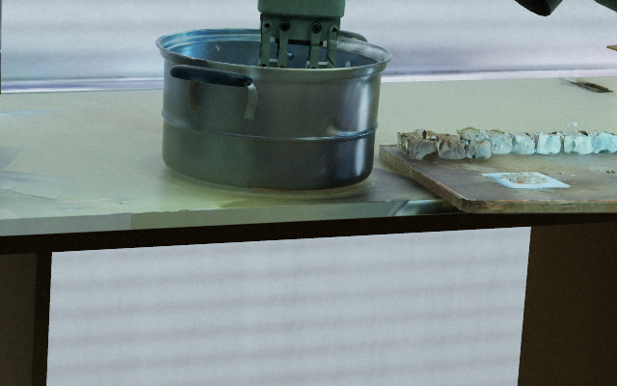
Operator: Relative to the camera, is pixel (x=558, y=241) nearer than the dumpling wrapper near (x=515, y=180)? (yes/no)
Robot: No
Operator: Which is closer: pixel (x=548, y=317), the brown cutting board near (x=599, y=182)? Answer in a sentence.
Robot: It's the brown cutting board near (x=599, y=182).
Operator: How far into the scene is pixel (x=363, y=45), counting from the camera? Tell me briefly.
Robot: Around 2.7 metres.
Operator: How much distance separates the camera from pixel (x=177, y=35)? Answer in a sentence.
Robot: I'd say 2.7 metres.
Operator: Pixel (x=540, y=148) is how far from the camera? Tell me briefly.
Robot: Estimated at 2.8 metres.
